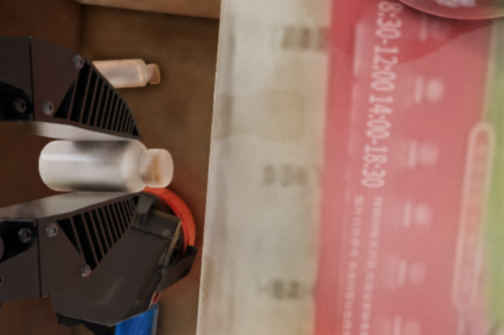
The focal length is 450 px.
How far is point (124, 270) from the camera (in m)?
0.294
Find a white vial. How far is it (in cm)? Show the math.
Location: (148, 169)
Endpoints: (39, 166), (173, 166)
Apparent size = 173 − 39 = 134 px
Actual size ≈ 5.1 cm
Distance from the camera = focal length × actual size ÷ apparent size = 450 × 5.1 ÷ 134 = 17.1 cm
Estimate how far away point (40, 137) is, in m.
0.310
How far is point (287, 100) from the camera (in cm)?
21.4
